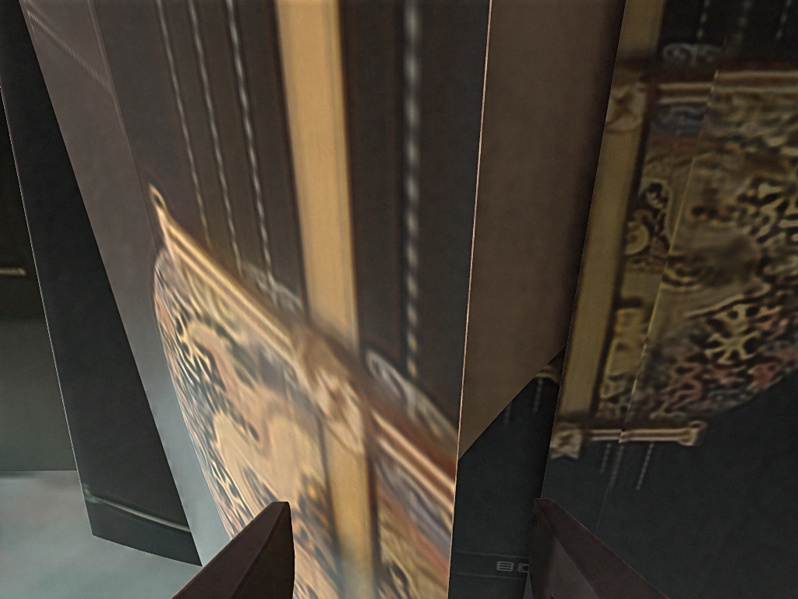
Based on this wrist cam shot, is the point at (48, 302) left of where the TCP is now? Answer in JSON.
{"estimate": true}
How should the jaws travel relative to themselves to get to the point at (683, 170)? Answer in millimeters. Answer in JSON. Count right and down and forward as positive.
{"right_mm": 68, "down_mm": -40, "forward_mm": 80}
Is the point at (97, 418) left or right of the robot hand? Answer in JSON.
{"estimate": "left"}
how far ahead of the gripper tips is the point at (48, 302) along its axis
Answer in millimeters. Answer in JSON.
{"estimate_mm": 138}
